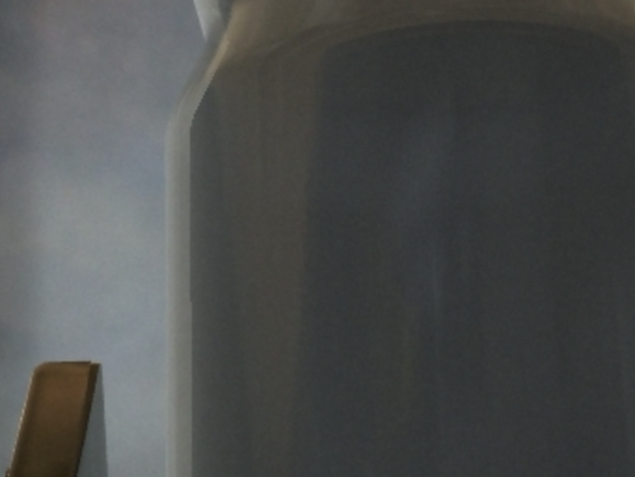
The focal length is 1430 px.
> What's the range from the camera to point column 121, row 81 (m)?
About 1.365 meters from the camera.
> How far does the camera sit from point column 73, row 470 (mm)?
It's about 128 millimeters away.
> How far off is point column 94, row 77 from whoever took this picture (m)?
Roughly 1.340 meters from the viewpoint.
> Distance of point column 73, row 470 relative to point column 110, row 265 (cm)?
Looks like 118.8 centimeters.
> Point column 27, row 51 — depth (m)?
1.288 meters from the camera.
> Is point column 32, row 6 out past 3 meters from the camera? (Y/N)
N
